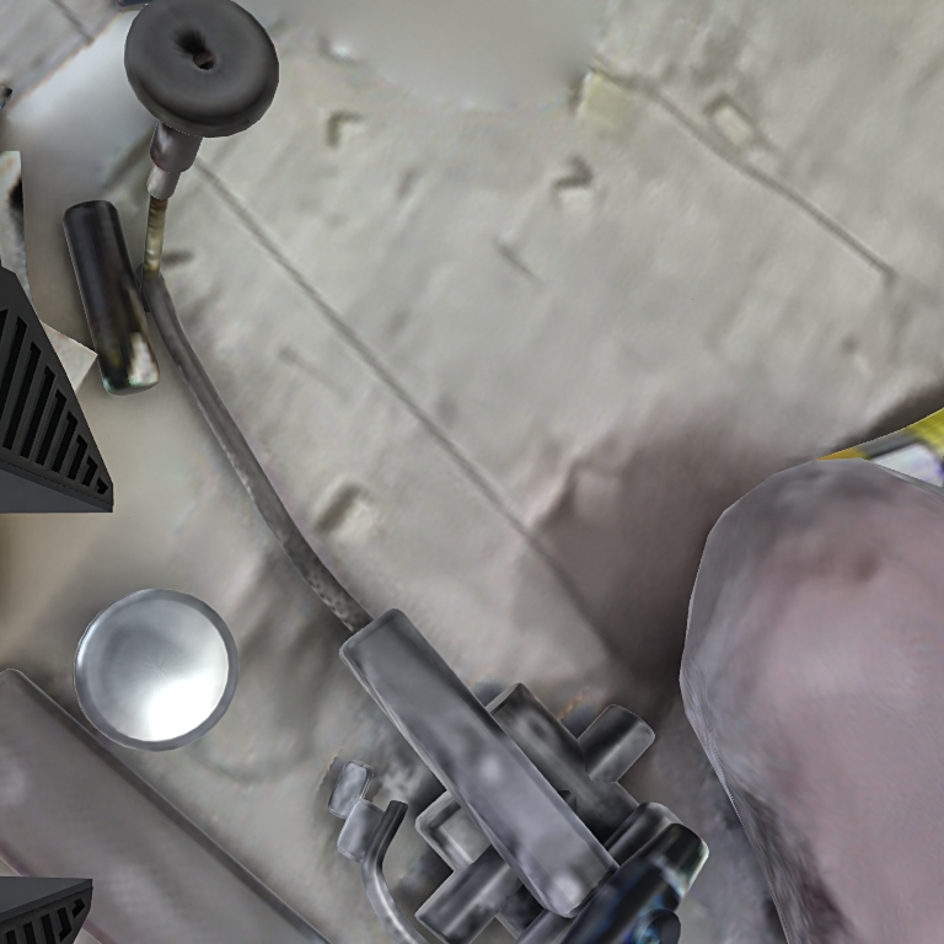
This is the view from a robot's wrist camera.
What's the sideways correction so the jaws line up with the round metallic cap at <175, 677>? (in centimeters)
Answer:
right: 0.7 centimeters
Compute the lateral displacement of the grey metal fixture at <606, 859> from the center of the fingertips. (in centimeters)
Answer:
right: 8.7 centimeters
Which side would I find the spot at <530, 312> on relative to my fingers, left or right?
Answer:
right
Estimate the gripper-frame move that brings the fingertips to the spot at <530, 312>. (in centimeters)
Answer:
right: 7.0 centimeters, then up: 9.6 centimeters, then forward: 13.2 centimeters
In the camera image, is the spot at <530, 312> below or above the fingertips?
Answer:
above
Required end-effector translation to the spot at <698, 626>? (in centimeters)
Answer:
right: 10.8 centimeters, then up: 1.4 centimeters, then forward: 10.4 centimeters
